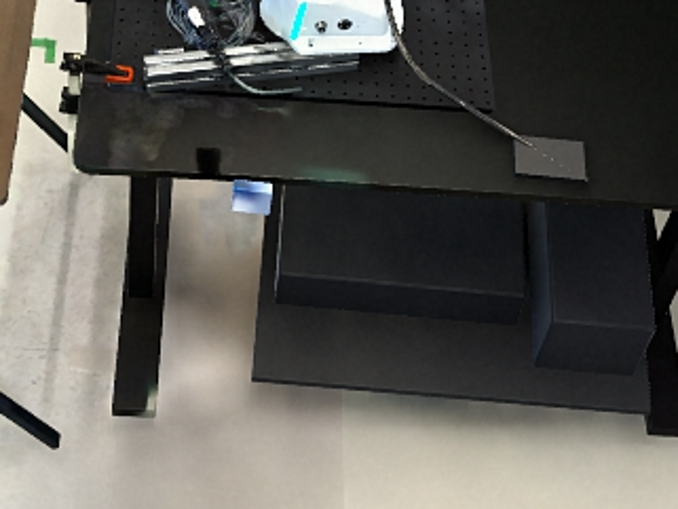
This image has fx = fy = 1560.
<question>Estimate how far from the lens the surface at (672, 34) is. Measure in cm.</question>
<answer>260 centimetres</answer>
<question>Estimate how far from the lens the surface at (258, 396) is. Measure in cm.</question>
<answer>299 centimetres</answer>
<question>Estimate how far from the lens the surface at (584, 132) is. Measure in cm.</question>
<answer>245 centimetres</answer>
